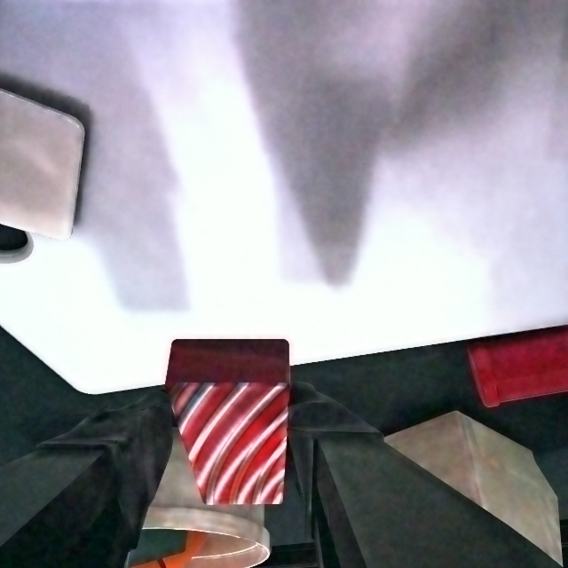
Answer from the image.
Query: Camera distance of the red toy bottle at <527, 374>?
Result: 20.0 centimetres.
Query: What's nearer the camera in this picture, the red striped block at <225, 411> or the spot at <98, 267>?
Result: The red striped block at <225, 411>.
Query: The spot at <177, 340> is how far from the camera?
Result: 10.1 centimetres.
